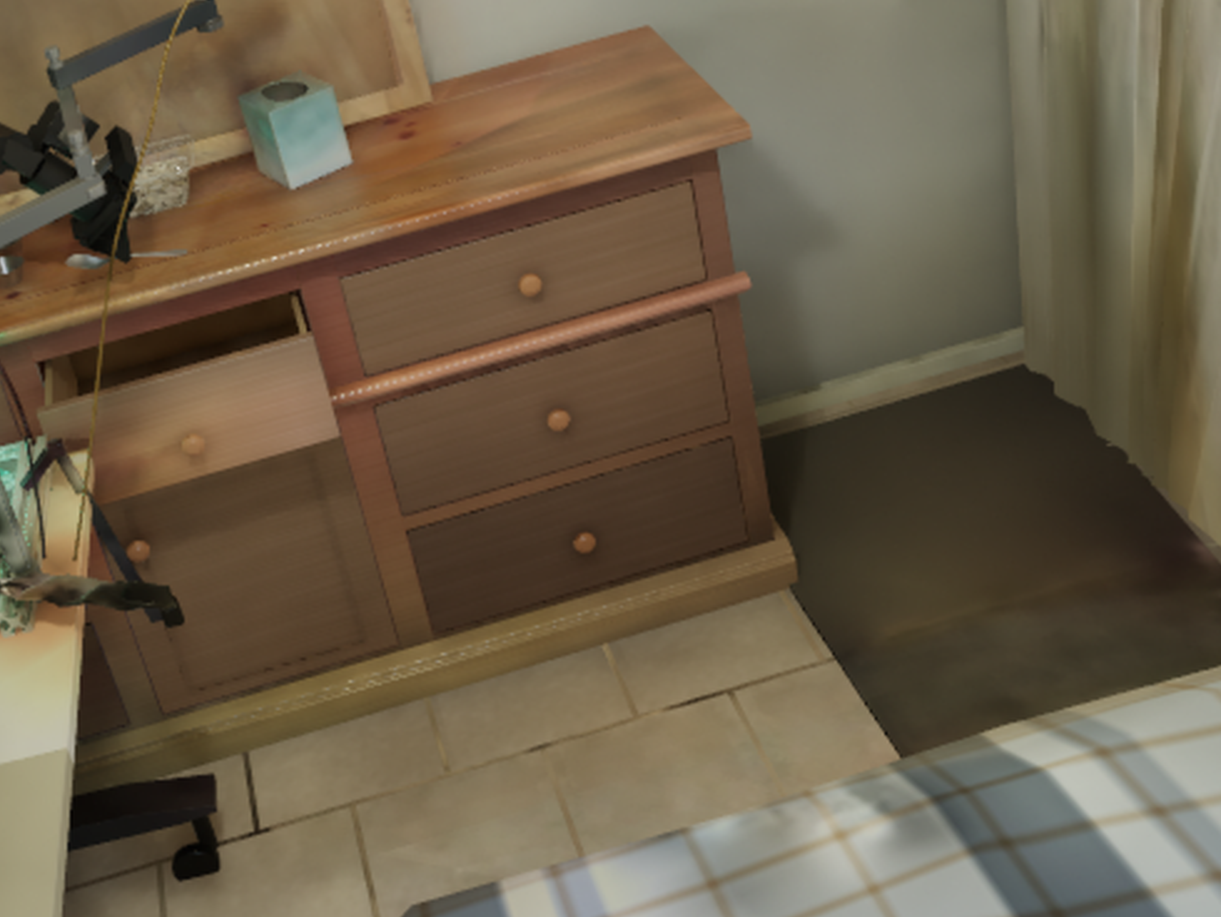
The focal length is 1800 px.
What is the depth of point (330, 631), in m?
2.944
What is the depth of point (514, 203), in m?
2.600
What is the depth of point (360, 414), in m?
2.775
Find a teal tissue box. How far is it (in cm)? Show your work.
Location: (302, 115)
Edges: (252, 142), (340, 118)
Size in pixels = √((340 - 252)² + (142 - 118)²) = 91 px
True size ≈ 14.7 cm
Depth = focal length × true size / size in pixels = 1800 × 14.7 / 91 = 290.8 cm
